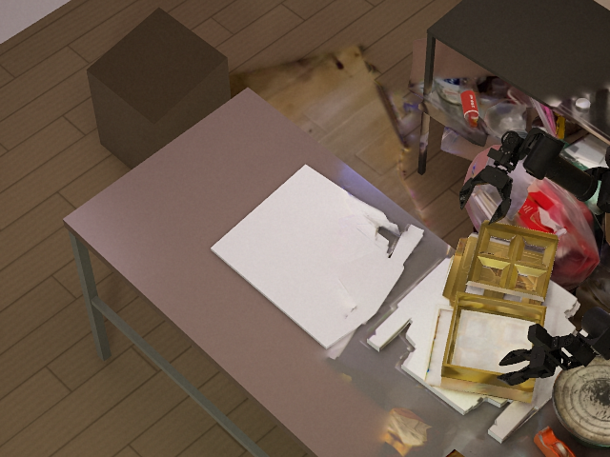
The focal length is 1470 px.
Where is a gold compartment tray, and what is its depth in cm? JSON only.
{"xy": [535, 269], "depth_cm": 441.6}
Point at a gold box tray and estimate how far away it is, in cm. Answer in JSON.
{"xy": [520, 397], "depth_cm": 413.9}
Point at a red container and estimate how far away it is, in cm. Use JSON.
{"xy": [464, 96], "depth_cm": 532.1}
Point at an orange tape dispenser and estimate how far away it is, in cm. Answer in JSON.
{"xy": [551, 447], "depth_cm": 403.4}
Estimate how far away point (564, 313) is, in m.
4.34
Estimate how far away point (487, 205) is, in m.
4.86
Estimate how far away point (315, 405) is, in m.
4.19
